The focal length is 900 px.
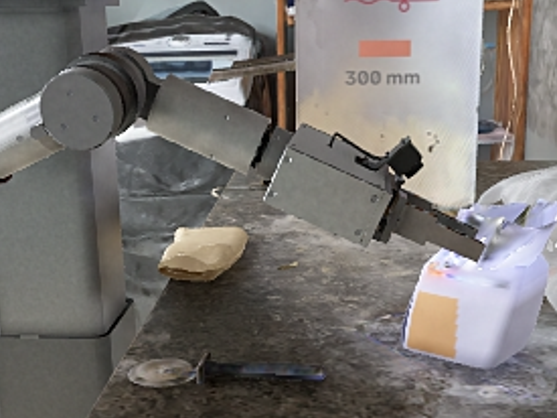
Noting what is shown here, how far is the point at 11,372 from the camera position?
1118 mm

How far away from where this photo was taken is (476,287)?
2.915ft

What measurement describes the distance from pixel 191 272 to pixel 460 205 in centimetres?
57.4

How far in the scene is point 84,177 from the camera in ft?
3.507

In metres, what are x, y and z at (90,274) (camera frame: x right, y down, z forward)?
(-0.228, 0.081, 1.094)

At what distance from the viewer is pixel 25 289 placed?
110.2 centimetres

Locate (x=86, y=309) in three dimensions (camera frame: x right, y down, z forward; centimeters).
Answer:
(-23.5, 12.4, 110.2)

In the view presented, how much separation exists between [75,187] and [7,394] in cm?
28.3

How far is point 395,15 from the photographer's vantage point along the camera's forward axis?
1.495 metres

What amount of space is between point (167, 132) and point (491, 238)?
1.136 ft

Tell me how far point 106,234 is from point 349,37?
23.17 inches

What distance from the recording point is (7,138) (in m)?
0.683

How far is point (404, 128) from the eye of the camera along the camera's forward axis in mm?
1534

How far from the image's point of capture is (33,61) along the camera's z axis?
1041mm

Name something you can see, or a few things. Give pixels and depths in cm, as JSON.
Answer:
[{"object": "black handled pizza cutter", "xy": [203, 370], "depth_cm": 87.7}, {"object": "beige dough", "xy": [191, 252], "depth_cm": 125.3}, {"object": "lilac white bag", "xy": [509, 285], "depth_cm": 87.3}]
